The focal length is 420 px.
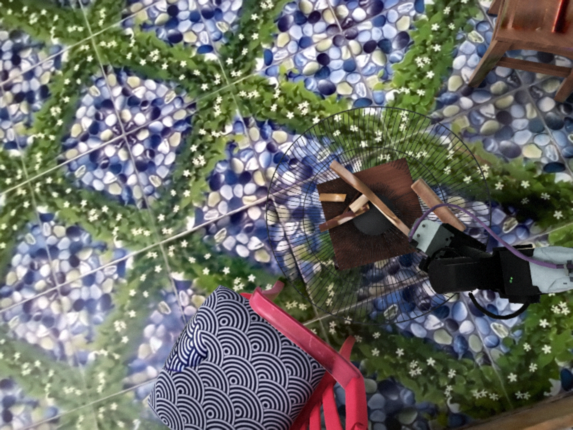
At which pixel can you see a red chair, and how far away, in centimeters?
(334,361), 73.7 centimeters

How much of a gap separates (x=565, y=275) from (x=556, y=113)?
32.65 inches

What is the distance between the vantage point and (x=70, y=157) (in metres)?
1.456

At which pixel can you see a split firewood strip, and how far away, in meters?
(363,187), 0.965 meters

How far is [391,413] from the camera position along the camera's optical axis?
1161 mm

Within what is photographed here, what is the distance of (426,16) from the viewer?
1263 millimetres

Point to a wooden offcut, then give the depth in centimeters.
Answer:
(428, 197), 92.7 centimeters

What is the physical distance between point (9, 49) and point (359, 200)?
4.784 ft

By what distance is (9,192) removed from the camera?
58.69 inches

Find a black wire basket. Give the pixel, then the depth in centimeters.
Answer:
(370, 218), 98.2 centimeters

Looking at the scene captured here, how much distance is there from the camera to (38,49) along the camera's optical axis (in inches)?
60.15

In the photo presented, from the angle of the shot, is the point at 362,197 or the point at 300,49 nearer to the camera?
the point at 362,197

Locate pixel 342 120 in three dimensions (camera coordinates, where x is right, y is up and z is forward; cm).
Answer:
(17.1, 29.0, 127.9)

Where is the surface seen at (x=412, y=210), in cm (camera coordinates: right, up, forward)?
(29.4, 1.0, 96.7)

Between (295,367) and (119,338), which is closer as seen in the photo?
(295,367)

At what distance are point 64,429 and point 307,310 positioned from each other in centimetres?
89.4

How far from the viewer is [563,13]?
94.6 cm

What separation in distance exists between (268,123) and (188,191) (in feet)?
1.114

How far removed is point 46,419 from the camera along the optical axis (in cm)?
136.8

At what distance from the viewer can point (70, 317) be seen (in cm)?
139.0

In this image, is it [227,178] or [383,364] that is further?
[227,178]
